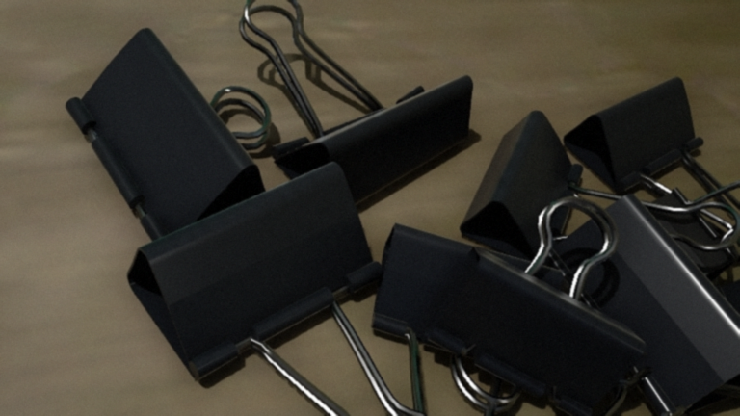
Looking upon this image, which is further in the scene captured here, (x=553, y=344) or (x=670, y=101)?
(x=670, y=101)

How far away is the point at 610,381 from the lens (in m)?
0.140

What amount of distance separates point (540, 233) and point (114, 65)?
0.302ft

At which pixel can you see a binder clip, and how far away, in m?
(617,153), 0.186 m

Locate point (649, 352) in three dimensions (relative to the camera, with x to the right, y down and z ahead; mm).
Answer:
(53, 27, 152)

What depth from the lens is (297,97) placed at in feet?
0.587

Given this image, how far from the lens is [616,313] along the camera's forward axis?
0.157m

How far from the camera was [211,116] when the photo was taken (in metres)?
0.154

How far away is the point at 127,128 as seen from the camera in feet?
0.529

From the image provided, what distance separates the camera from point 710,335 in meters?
0.147

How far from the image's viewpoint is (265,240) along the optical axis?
14.2cm

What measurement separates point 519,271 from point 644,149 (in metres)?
0.066

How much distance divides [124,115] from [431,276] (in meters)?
0.069

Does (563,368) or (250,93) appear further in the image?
(250,93)

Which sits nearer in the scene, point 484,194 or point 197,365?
point 197,365

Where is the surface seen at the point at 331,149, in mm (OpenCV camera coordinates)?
(-7, -11, 155)

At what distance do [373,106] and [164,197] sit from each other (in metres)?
0.056

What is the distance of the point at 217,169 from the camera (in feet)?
0.489
